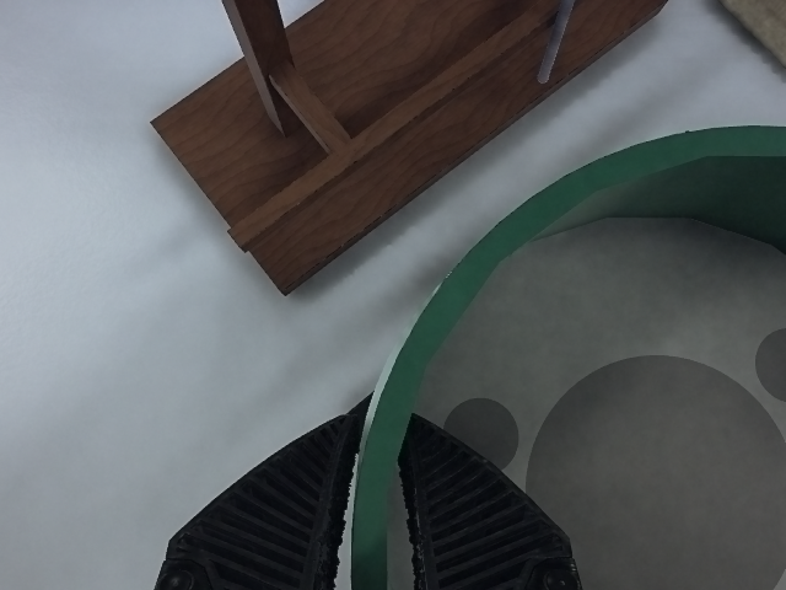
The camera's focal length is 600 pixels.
What distance lies between the long thin utensil and the tips of the gripper in m? Leave out the unit.
0.15

